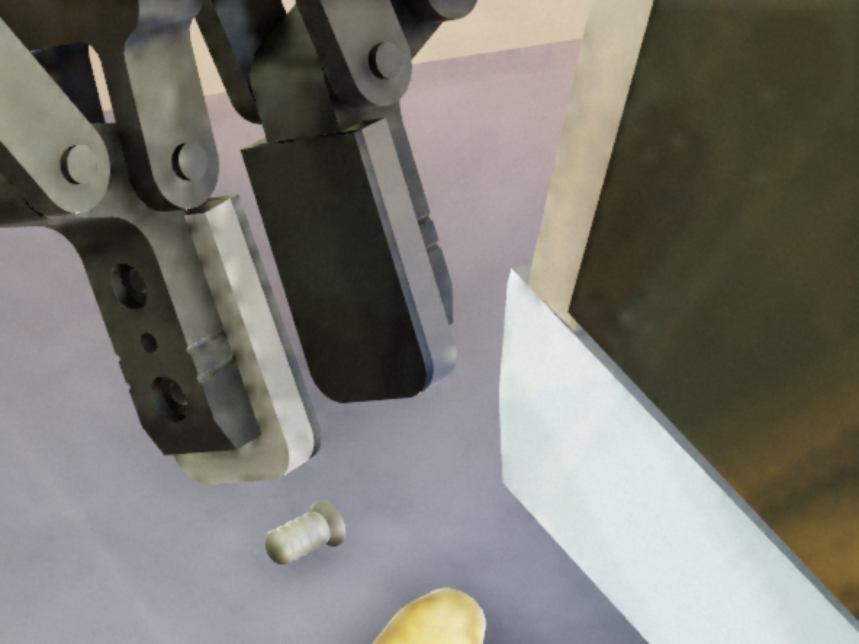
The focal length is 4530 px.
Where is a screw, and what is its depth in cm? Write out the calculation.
Position in the image: (298, 534)
Edge pixels: (267, 553), (340, 516)
Apparent size = √((340 - 267)² + (553 - 516)²) = 82 px
Real size ≈ 1.1 cm
Distance from the camera = focal length × real size / apparent size = 4530 × 1.1 / 82 = 60.8 cm
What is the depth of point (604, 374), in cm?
56.2
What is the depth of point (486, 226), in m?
0.694
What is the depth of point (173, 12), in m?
0.575
